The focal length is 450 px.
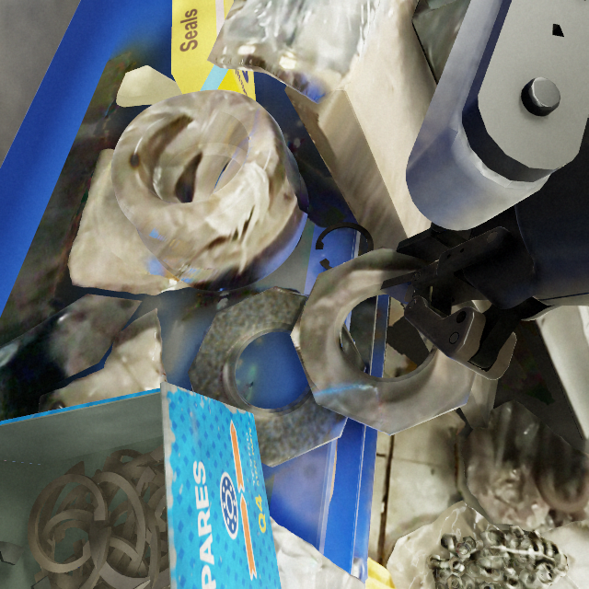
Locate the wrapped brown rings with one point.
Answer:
(216, 162)

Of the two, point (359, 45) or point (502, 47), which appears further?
point (359, 45)

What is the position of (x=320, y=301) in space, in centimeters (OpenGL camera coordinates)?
(1.7, -0.5, -29.8)

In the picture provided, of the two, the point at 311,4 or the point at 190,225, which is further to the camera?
the point at 190,225

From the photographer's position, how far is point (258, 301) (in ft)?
1.06

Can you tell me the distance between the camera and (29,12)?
573mm

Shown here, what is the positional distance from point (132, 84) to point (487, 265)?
33.9cm

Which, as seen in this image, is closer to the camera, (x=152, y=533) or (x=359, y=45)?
(x=152, y=533)

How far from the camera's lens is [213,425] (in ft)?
0.66

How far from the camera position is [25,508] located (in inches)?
9.95

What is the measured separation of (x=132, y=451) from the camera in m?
0.25

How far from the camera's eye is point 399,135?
329mm

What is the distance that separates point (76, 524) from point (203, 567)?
0.12 meters

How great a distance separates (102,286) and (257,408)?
0.16 m

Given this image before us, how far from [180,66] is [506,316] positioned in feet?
0.97

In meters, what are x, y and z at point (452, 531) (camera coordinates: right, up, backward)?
(0.327, -0.491, -0.935)

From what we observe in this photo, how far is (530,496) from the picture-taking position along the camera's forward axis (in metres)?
0.91

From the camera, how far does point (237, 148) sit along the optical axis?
0.35 meters
